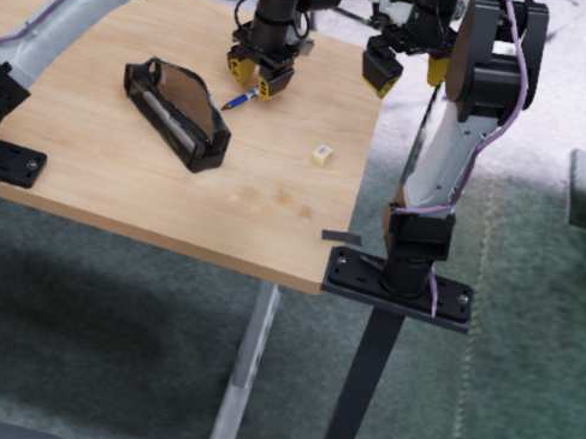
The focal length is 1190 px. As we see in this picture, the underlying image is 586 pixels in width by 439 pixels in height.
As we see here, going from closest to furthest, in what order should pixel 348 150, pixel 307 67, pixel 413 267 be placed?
pixel 413 267 → pixel 348 150 → pixel 307 67

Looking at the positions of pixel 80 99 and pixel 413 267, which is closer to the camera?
pixel 413 267

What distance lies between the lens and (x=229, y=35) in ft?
6.590

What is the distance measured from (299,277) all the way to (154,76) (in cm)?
42.5

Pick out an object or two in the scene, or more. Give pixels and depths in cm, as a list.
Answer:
- black mesh pencil case (166, 108): 170.8 cm

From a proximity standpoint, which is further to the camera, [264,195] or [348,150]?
[348,150]

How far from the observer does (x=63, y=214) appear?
164.1 centimetres

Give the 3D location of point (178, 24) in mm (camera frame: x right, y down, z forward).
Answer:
(-191, -326, 1999)

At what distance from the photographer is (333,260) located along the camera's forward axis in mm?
1643

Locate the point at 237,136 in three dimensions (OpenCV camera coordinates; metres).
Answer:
(-0.084, -0.126, 1.815)

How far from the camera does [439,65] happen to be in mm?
1699

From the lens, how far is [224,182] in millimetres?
1731

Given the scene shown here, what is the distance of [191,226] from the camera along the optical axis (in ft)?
5.408

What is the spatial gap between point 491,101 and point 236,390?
0.989 metres

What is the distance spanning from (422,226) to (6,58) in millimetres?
584

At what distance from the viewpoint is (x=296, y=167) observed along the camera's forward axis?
179.1cm

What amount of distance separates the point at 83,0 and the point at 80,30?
4.6 centimetres

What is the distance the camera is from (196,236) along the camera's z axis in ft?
5.369
